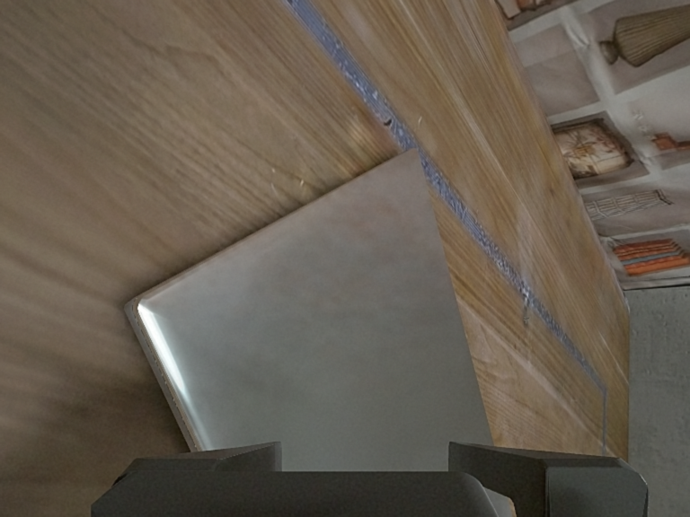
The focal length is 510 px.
In gripper-forward terms, how far away is pixel (387, 170) from the tips? Tell me briefly.
Approx. 15.8 centimetres.

what sideways move puts the gripper in line with pixel (412, 316)? Answer in a sentence.
I'd say 3.8 centimetres right.

Q: how far are the fingertips from pixel (103, 358)? Answer in a sentence.
The fingertips are 10.4 centimetres from pixel (103, 358).

How far is pixel (387, 170) displaced sideways from the gripper fingers? Tell me briefly.
2.0 centimetres right or so.

Would pixel (412, 316) remain out ahead of the end effector after it moves 40 centimetres forward?
No

